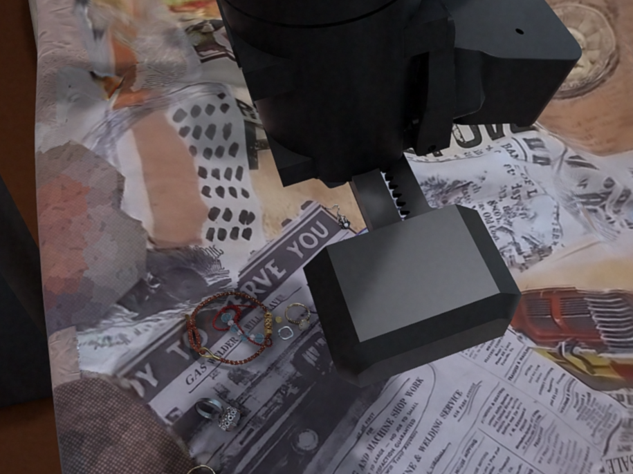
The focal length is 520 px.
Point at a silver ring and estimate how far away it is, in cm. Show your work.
Pixel: (233, 415)
Endpoints: (194, 404), (237, 422)
Size in pixels = √((237 - 194)² + (422 - 404)²) = 47 px
Physical size ≈ 3.0 cm
Distance = focal length × physical size / size in pixels = 520 × 3.0 / 47 = 33.2 cm
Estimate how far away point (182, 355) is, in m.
0.364
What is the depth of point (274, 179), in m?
0.457
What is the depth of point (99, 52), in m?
0.502
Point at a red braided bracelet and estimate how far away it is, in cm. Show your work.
Pixel: (192, 325)
Endpoints: (186, 328), (272, 328)
Size in pixels = 272 - 186 = 86 px
Physical size ≈ 6.1 cm
Distance = focal length × physical size / size in pixels = 520 × 6.1 / 86 = 36.9 cm
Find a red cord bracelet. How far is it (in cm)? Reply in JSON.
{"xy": [236, 327], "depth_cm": 38.1}
